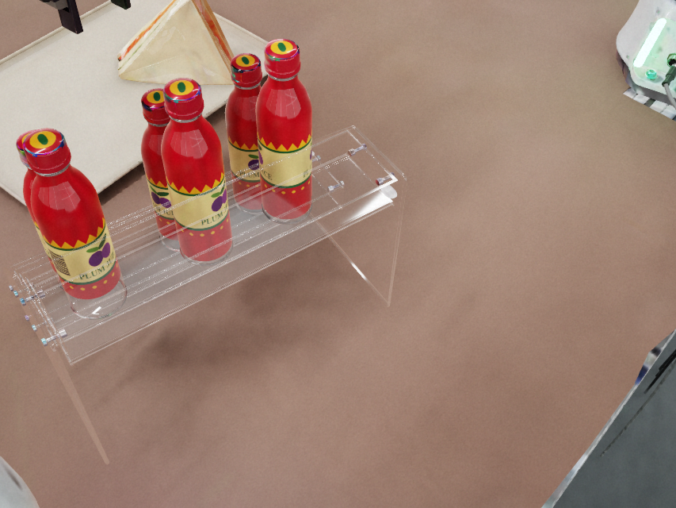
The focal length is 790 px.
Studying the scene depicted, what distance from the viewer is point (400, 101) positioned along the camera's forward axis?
3.269ft

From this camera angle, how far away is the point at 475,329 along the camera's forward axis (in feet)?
2.570

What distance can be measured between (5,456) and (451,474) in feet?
1.263

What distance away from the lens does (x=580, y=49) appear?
3.528 feet

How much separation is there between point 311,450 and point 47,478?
0.224 meters

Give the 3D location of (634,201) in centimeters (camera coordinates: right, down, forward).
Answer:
(34.1, -6.1, 90.0)

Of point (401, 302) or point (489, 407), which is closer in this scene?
point (489, 407)

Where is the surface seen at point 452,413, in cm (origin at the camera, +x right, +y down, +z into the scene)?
(10.6, 14.6, 72.5)

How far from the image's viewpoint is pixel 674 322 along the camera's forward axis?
0.786 meters

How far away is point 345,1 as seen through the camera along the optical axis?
1.127 m

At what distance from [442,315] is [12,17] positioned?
72.1 cm

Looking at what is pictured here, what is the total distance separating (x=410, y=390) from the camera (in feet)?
2.423

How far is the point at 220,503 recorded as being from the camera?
66.8 centimetres

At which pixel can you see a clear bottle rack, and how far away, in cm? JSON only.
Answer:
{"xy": [172, 275], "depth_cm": 62.5}

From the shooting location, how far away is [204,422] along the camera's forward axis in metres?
0.714

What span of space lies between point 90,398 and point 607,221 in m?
0.573

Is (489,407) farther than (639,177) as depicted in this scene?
No

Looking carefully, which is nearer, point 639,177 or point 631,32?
point 639,177
